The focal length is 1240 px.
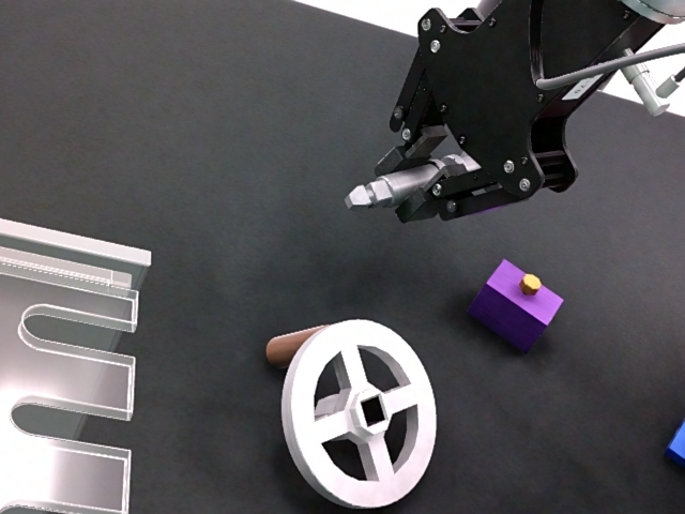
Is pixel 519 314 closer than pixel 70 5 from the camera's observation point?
Yes

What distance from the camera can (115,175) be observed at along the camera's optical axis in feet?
1.81

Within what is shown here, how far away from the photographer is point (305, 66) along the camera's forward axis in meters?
0.67

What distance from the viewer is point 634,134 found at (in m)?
0.76

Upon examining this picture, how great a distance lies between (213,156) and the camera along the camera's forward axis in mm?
588

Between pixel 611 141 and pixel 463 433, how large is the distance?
284mm

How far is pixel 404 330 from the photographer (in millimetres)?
555

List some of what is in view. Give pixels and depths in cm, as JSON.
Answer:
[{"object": "handwheel", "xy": [346, 418], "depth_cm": 46.8}, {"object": "purple block", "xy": [522, 305], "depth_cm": 56.5}]

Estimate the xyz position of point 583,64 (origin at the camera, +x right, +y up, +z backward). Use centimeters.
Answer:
(8.8, 7.0, -44.9)

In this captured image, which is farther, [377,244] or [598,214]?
[598,214]

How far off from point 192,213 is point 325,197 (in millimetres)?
75

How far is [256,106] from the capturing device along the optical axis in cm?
63.0

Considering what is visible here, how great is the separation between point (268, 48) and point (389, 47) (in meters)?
0.08

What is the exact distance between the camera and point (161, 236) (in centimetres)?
53.7

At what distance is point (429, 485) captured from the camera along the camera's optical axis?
0.50 meters

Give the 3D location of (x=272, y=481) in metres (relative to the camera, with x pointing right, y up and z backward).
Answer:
(-0.026, -0.085, -0.467)

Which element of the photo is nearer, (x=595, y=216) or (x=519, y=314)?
(x=519, y=314)

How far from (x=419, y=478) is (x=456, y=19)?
18.7 cm
